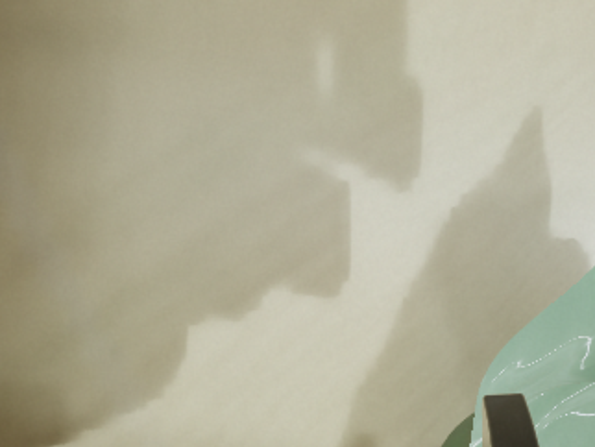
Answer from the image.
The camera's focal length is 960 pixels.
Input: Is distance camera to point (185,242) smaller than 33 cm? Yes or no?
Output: yes
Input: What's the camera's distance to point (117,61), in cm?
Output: ~14.6 cm
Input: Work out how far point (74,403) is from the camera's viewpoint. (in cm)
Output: ~14.8 cm
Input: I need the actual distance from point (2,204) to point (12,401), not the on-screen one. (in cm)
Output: ~2.7 cm
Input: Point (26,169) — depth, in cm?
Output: ~13.6 cm
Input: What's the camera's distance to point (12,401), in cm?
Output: ~13.9 cm
